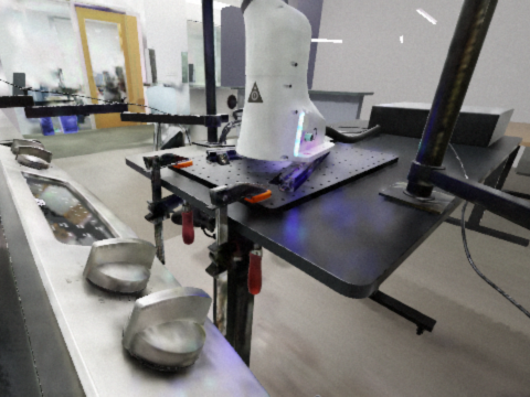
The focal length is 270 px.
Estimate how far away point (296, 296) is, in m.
1.475
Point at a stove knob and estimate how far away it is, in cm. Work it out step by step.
Location: (105, 264)
Endpoints: (88, 255), (149, 270)
Apparent span = √((149 − 88)² + (270 − 255)²) = 63 px
Real span ≈ 5.2 cm
Distance = focal length × real span / apparent span = 270 × 5.2 / 63 = 22.3 cm
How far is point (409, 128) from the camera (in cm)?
92.7
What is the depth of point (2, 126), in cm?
80.1
